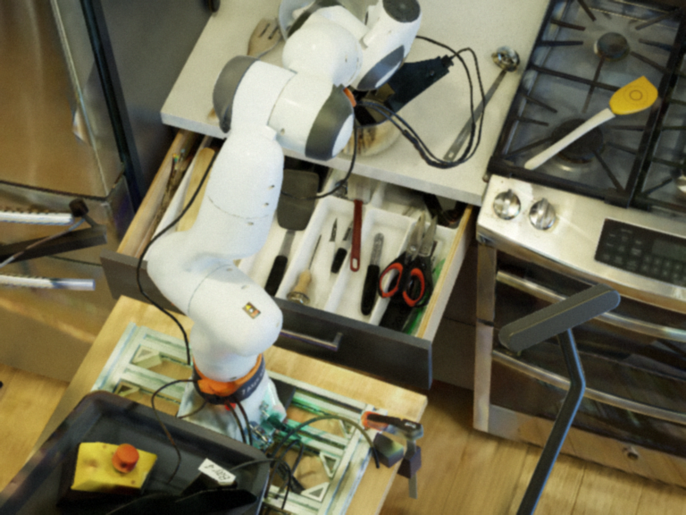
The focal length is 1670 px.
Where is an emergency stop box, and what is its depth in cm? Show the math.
Pixel: (101, 467)
Edges: (60, 474), (149, 474)
Size in pixels = 149 - 60 = 89 px
Physical size ≈ 15.1 cm
Depth = focal length * physical size / size in pixels = 1670 * 15.1 / 89 = 283.3 cm
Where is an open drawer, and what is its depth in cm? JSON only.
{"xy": [397, 361], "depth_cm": 311.9}
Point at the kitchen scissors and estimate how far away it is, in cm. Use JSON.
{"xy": [414, 242], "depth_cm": 324.5}
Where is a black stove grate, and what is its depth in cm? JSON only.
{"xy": [495, 163], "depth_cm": 314.3}
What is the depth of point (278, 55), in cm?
338.9
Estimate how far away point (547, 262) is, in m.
3.117
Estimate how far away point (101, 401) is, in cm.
275.3
